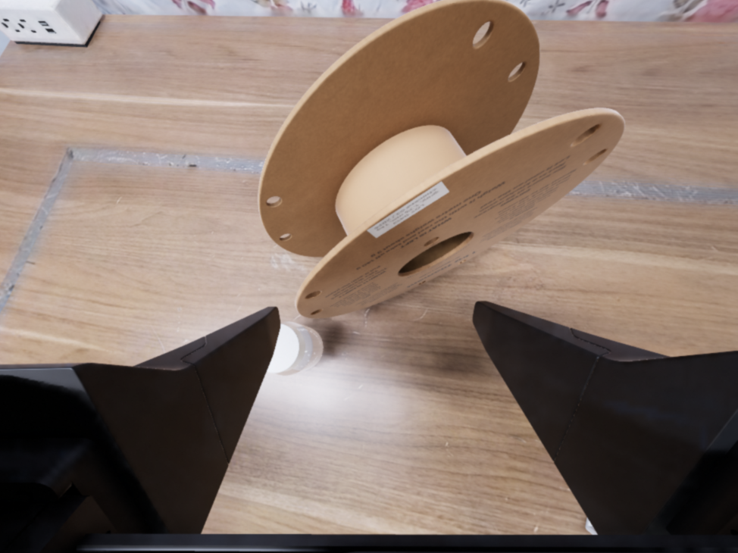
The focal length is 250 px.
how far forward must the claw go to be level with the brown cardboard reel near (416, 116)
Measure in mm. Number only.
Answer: 63
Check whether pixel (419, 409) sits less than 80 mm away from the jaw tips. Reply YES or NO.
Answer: NO
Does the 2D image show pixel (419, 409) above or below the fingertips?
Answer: below
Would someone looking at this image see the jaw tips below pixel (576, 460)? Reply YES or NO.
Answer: NO
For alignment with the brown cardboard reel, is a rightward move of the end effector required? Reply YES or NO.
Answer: YES
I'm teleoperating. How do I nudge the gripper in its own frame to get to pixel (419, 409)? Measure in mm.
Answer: 54 right, 147 down, 80 forward
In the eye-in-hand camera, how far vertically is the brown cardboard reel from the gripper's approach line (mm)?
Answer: 88 up
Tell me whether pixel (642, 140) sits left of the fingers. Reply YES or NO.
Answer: NO
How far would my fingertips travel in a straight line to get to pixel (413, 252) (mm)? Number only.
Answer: 50
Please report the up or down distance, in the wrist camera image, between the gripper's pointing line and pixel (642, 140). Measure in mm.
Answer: 100 up
